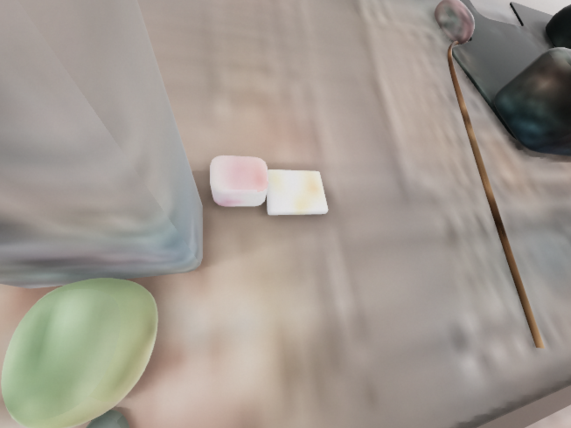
true distance point (197, 236) to the white slab at (289, 186): 0.074 m
closest to lens, the white slab at (289, 186) or the pink white rounded cube at (249, 183): the pink white rounded cube
point (197, 236) depth (from camera): 0.122 m
closest to lens, point (527, 10) or point (28, 318): point (28, 318)
which nearer point (53, 362) or point (495, 104): point (53, 362)
the pink white rounded cube at (249, 183)–point (88, 291) distance: 0.089 m
point (131, 250) / point (527, 10) distance: 0.944 m
point (88, 291) depth estimate: 0.098 m
